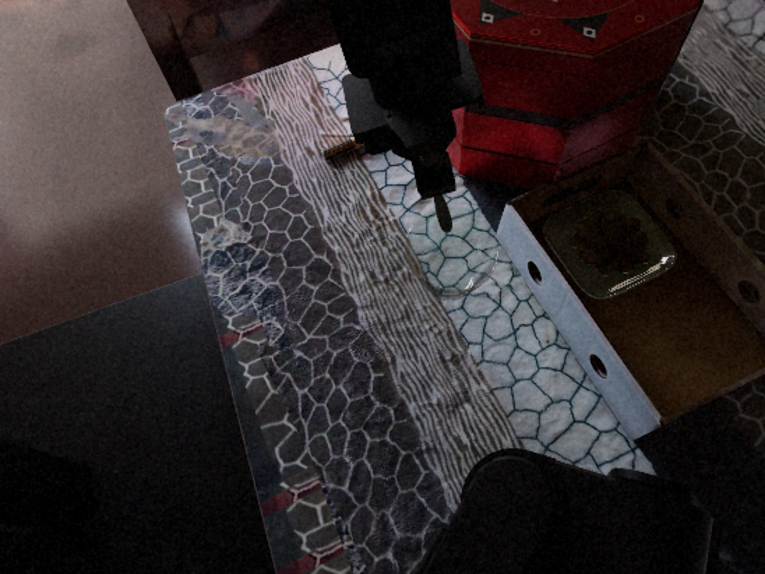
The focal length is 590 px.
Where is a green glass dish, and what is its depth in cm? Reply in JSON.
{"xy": [614, 282], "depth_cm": 61.8}
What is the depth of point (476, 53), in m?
0.543
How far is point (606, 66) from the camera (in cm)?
52.6
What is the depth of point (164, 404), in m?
0.816
